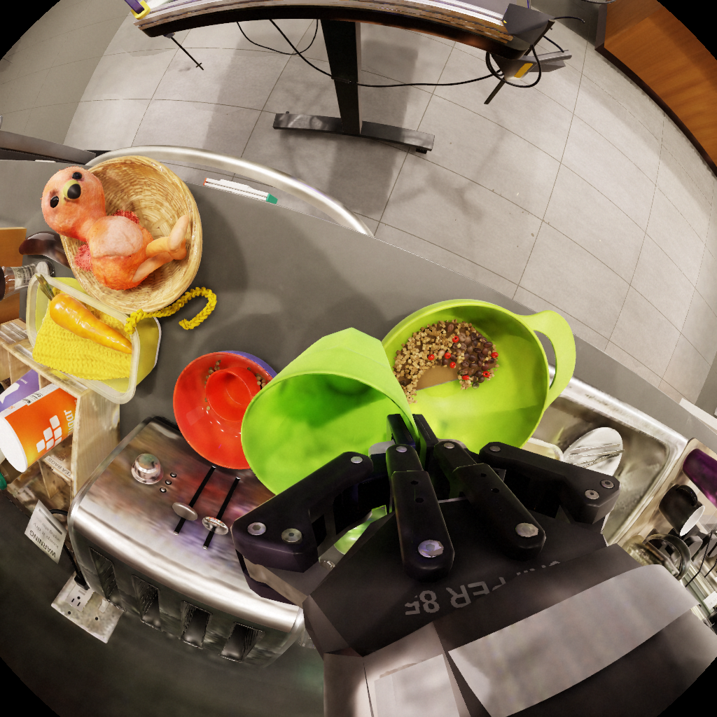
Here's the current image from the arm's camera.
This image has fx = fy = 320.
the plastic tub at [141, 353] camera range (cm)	31.2
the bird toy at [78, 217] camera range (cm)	21.9
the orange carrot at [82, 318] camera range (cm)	26.5
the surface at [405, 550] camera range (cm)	6.4
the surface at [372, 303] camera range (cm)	34.9
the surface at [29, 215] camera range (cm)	29.8
